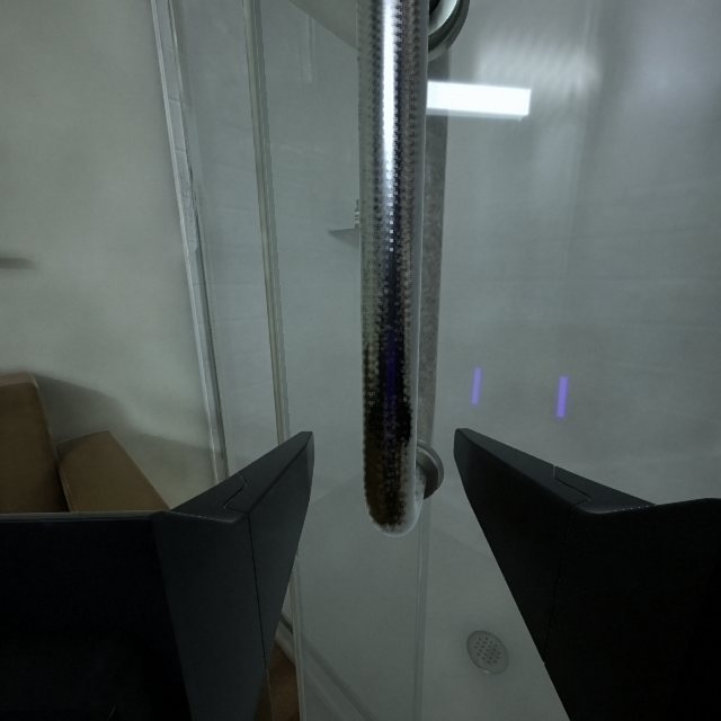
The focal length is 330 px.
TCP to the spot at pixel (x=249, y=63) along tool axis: 81mm.
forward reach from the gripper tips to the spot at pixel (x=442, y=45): 57mm.
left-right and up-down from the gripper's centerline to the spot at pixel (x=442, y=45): Right: 26mm and up: 143mm.
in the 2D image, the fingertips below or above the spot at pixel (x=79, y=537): Above.
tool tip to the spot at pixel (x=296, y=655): 229mm.
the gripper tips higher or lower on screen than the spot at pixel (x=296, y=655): Higher.
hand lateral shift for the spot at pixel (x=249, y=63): Left: 57mm.
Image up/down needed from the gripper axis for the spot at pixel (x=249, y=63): Up.
